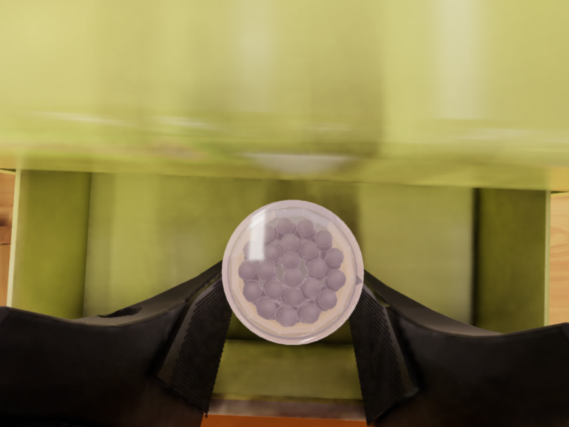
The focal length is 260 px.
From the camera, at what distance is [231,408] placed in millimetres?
113

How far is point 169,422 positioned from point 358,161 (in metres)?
0.093

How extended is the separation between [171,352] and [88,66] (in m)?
0.075

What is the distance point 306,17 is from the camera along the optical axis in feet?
0.207

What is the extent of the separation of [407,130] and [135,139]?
0.067 metres

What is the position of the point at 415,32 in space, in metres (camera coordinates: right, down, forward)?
(0.031, -0.043, 0.063)

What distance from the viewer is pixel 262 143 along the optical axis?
0.066 meters

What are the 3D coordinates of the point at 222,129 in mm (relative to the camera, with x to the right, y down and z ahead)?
(-15, -20, 64)

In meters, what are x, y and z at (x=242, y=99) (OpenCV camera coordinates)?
(-0.010, -0.027, 0.063)

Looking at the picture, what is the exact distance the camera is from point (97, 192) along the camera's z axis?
6.50 inches

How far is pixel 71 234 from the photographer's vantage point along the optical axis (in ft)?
0.498

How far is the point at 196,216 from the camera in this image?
6.44 inches

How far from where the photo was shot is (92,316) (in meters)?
0.067

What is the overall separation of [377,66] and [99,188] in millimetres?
172

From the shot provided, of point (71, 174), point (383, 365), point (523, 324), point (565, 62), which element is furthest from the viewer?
point (71, 174)

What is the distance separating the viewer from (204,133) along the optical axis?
2.54 inches

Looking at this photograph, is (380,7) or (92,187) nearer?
(380,7)

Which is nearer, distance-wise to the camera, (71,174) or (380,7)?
(380,7)

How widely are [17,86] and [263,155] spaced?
6.0 cm

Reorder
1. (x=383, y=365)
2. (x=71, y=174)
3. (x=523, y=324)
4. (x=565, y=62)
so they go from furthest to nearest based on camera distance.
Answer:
(x=71, y=174) > (x=523, y=324) > (x=383, y=365) > (x=565, y=62)

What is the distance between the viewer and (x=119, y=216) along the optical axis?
0.539 feet

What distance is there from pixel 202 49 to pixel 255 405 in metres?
0.131

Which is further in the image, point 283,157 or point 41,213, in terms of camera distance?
point 41,213
